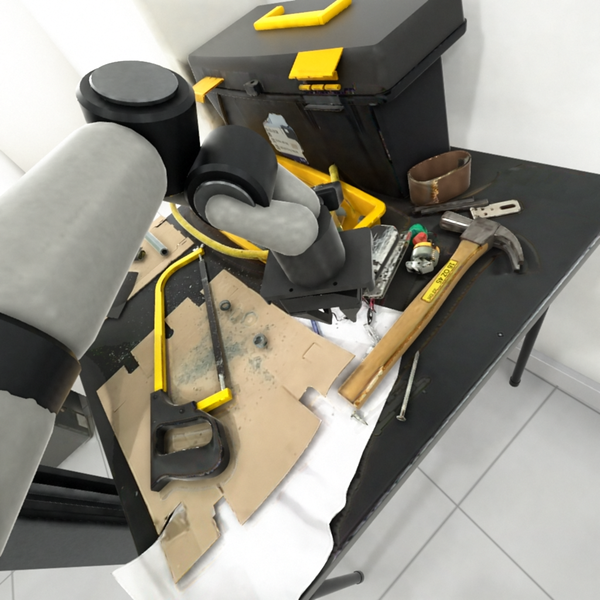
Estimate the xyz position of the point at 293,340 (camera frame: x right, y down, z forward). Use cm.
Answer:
(-1.0, 5.9, 47.9)

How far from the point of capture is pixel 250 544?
0.354m

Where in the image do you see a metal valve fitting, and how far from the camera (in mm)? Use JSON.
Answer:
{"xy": [419, 264], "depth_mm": 455}

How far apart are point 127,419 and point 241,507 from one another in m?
0.247

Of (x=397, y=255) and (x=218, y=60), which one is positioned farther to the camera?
(x=218, y=60)

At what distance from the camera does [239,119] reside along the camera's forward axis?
709mm

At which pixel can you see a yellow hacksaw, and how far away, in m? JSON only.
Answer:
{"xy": [195, 468], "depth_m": 0.400}

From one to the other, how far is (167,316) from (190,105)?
1.576 feet

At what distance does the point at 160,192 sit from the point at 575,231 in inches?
19.57

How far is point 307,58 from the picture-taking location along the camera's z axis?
448mm

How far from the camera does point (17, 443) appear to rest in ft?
0.348

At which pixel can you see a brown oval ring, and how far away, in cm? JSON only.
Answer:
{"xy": [450, 176], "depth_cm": 50.2}

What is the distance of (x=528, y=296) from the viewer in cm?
40.3

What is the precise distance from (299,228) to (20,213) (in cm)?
15.3

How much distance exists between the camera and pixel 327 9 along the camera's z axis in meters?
0.487

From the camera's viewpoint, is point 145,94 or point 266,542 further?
point 266,542

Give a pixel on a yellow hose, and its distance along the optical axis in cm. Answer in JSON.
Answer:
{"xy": [208, 240], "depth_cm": 61.9}

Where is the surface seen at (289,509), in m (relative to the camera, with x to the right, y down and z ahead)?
(-0.012, 0.226, 0.359)

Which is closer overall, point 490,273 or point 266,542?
point 266,542

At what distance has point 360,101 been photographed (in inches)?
17.30

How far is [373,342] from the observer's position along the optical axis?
43.5 cm
